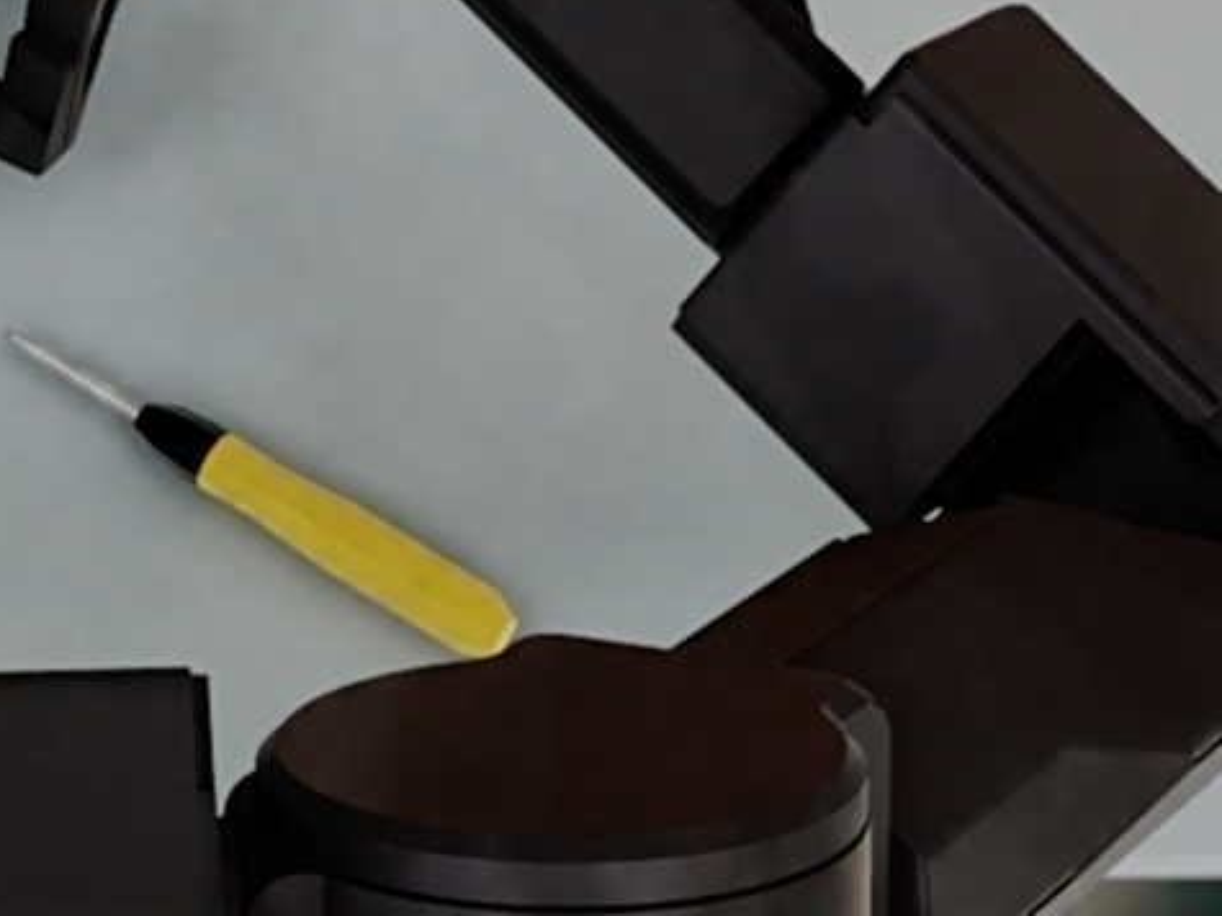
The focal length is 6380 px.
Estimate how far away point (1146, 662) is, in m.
1.427
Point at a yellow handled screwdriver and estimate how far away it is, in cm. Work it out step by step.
Pixel: (248, 472)
Edges: (3, 329), (508, 640)
Apparent size = √((508 - 3)² + (640 - 329)²) = 593 px
Real size ≈ 17.0 cm
Distance from the camera = focal length · real size / apparent size = 6380 · 17.0 / 593 = 182.9 cm
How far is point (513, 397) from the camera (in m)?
1.797
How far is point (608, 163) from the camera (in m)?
1.843
